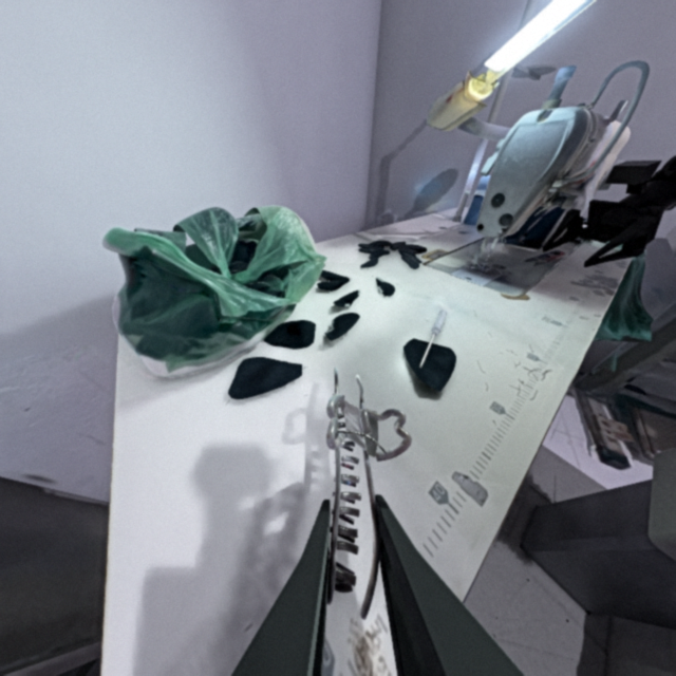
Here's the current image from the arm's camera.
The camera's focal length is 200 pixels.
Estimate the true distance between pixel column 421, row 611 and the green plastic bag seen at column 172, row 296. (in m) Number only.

0.252

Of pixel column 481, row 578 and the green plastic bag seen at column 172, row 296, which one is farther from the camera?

pixel column 481, row 578

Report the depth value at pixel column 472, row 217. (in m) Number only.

0.644

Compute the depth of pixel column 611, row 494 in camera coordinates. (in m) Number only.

0.366

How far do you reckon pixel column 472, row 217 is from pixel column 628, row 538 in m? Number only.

0.769

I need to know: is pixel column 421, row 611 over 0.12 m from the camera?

no

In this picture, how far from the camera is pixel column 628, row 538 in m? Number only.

0.296

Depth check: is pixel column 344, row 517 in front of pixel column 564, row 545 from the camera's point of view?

yes

